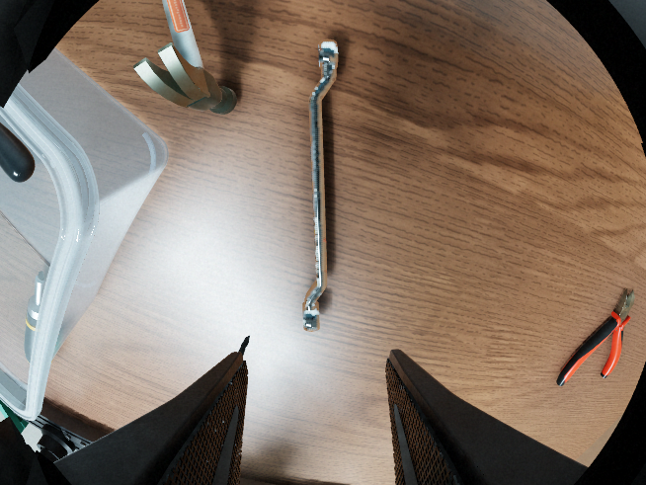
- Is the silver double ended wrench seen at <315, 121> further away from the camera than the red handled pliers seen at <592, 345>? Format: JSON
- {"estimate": false}
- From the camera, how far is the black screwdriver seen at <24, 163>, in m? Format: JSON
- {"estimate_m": 0.143}
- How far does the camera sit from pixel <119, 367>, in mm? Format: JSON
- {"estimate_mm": 234}
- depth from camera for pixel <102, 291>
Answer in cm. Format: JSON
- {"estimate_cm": 20.3}
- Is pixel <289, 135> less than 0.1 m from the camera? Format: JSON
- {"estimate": false}
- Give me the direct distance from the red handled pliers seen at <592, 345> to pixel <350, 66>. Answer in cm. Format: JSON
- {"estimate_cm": 30.1}
